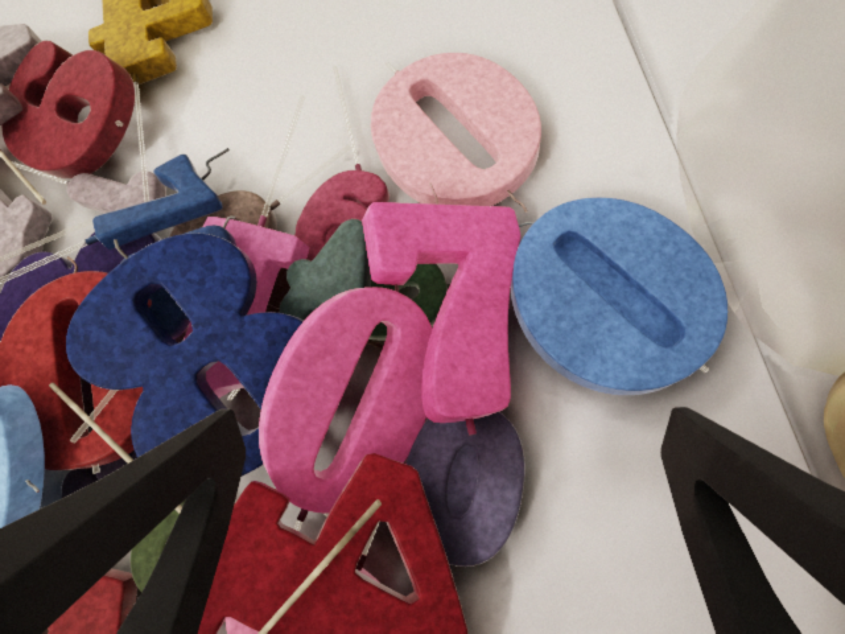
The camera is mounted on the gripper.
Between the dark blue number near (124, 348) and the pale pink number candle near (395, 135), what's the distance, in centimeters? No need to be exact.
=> 13
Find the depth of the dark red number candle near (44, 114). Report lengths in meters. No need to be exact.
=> 0.23
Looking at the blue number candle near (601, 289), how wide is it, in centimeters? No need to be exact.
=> 7
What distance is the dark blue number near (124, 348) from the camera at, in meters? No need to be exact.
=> 0.16
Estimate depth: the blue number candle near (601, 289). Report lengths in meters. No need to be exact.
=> 0.18
